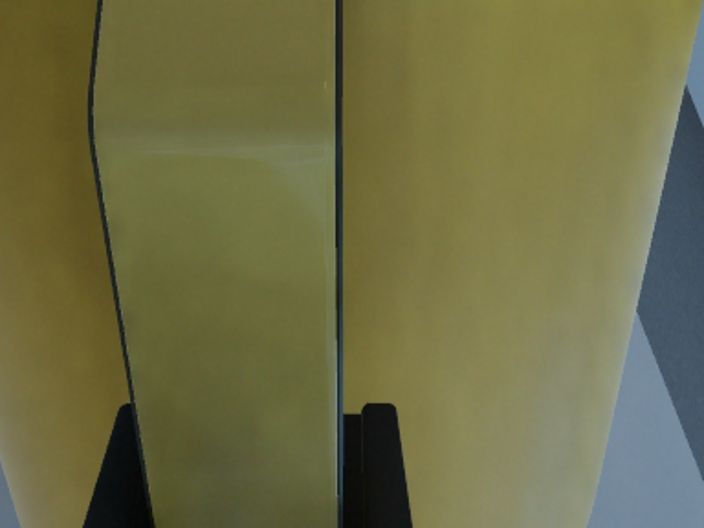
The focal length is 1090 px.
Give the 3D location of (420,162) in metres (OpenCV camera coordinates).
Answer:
(0.009, -0.013, 0.141)

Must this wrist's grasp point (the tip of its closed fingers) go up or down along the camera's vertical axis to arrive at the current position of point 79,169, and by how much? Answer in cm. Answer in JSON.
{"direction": "up", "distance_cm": 3.9}

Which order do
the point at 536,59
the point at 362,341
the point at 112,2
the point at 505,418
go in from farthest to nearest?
the point at 505,418
the point at 362,341
the point at 536,59
the point at 112,2

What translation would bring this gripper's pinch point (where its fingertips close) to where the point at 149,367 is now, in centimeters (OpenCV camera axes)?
(-0.7, -1.7, -4.0)

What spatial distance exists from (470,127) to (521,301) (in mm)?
37

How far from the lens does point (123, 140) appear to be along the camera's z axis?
8.4 cm

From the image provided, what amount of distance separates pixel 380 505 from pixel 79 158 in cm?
6.0

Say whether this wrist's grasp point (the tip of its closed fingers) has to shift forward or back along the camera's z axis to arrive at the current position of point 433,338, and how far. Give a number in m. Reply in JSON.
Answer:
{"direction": "forward", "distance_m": 0.024}

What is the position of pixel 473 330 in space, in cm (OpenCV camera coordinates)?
(1.8, 1.0, 16.5)

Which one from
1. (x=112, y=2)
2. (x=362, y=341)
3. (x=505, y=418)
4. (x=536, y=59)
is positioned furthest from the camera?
(x=505, y=418)

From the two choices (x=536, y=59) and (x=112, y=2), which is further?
(x=536, y=59)

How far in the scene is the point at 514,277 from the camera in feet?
0.531

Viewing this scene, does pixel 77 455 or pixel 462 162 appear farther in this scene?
pixel 77 455

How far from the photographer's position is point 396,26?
0.127m

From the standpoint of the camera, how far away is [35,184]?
0.488 feet

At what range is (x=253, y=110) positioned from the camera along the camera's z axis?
0.084 metres

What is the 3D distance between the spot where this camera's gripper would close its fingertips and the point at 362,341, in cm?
2.9

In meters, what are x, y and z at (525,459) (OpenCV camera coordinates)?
(0.031, 0.035, 0.196)

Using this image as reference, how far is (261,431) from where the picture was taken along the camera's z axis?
10.3 cm

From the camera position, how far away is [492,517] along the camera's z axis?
0.202 meters

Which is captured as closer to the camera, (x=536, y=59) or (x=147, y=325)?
(x=147, y=325)

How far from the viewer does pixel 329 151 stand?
0.278 ft

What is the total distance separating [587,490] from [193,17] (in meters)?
0.176

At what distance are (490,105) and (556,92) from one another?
0.011m

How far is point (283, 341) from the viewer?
0.315ft

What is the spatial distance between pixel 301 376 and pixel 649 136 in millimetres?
91
